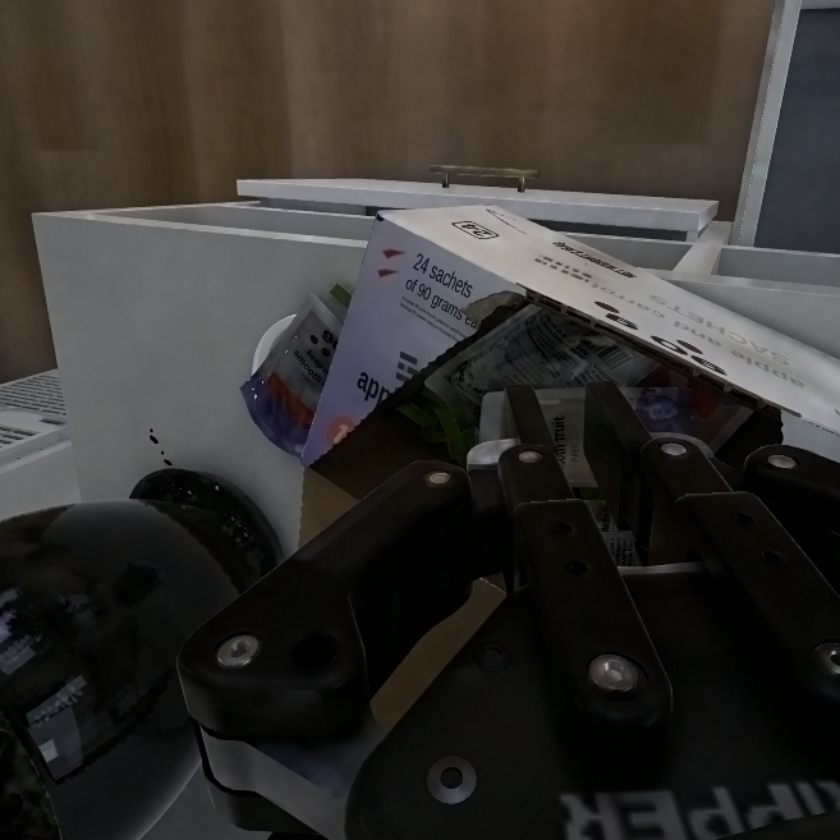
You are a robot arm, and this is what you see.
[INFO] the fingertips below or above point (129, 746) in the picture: above
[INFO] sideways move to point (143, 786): left by 0.213 m
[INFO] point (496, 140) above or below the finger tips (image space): above
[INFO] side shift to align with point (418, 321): left by 0.041 m
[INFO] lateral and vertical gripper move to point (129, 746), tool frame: left by 0.215 m and down by 0.265 m
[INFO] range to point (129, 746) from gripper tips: 0.360 m
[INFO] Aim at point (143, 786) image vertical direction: down
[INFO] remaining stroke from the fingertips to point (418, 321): 0.109 m
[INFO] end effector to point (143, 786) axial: 0.112 m
